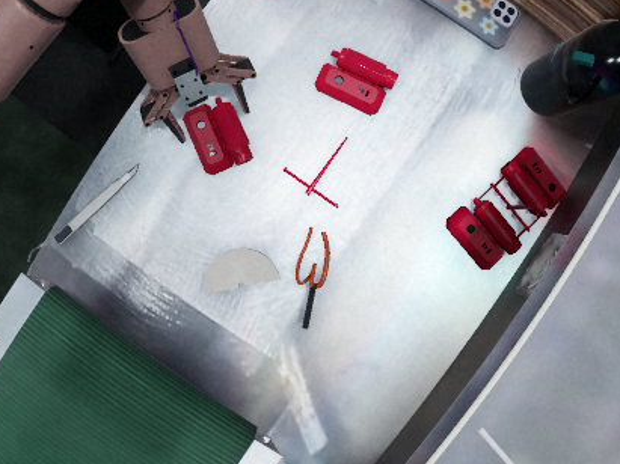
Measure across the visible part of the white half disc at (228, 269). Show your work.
Physical size ≈ 8.8 cm
Edges: (205, 274), (271, 261)
Size in the image = √((271 - 205)² + (274 - 261)²) = 67 px
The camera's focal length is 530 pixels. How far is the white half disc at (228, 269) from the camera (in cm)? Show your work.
Distance from the camera = focal length · physical size / size in the image = 530 · 8.8 / 67 = 69.6 cm
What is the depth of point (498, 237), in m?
0.685
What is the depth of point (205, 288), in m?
0.682
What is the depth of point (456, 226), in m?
0.687
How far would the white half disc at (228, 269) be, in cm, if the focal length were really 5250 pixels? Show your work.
Distance from the camera = focal length · physical size / size in the image = 5250 · 8.8 / 67 = 689.6 cm
